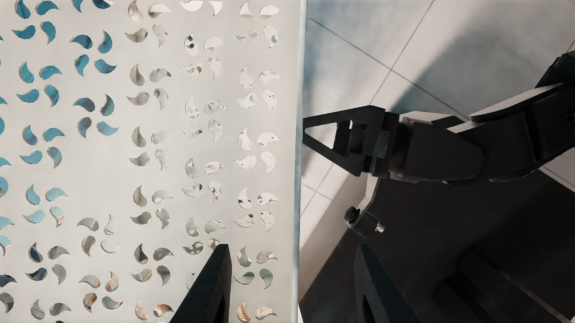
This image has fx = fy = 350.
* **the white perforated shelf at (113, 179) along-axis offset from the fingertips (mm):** 48
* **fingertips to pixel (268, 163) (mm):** 302
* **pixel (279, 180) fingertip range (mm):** 49
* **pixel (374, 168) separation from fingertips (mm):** 237
